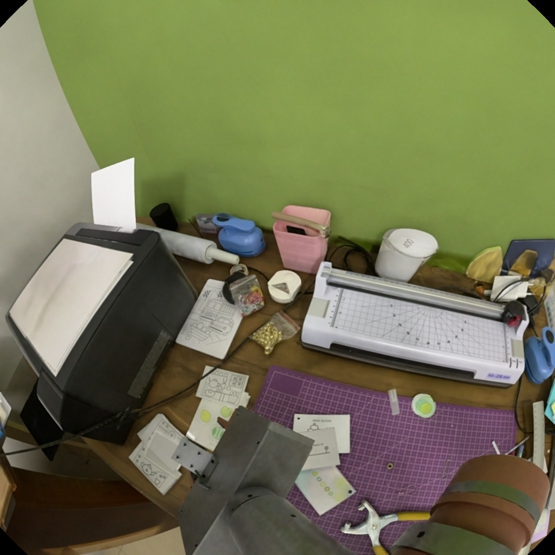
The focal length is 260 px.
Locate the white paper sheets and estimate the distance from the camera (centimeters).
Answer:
(54, 331), 28.7 centimeters

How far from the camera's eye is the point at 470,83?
7.86 inches

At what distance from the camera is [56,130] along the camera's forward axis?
444 millimetres

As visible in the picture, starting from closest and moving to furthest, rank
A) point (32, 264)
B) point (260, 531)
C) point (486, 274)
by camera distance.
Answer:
point (260, 531) → point (486, 274) → point (32, 264)

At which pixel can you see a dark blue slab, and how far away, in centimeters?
(543,247), 29.8 centimeters

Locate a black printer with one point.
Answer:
(96, 384)

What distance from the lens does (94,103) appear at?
42.7 cm

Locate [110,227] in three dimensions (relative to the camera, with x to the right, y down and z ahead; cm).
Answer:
(-34.2, -10.3, 44.4)

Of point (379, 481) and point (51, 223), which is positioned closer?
point (379, 481)

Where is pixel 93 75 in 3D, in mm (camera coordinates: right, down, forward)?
(-432, -475, 357)

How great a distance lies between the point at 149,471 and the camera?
29.7 centimetres

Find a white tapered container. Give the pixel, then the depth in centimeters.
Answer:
[414,250], 37.5 centimeters

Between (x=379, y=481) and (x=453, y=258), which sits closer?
(x=379, y=481)

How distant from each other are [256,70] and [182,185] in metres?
0.346

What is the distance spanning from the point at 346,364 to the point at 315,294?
124mm

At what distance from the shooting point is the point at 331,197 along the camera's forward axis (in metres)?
0.454

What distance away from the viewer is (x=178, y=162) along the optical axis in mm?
518

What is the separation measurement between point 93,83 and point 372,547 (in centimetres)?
102.0

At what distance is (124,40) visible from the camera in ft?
0.932

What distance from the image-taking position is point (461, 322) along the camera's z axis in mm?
326

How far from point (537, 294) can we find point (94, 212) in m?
1.030

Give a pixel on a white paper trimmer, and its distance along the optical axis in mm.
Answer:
(485, 347), 291 mm
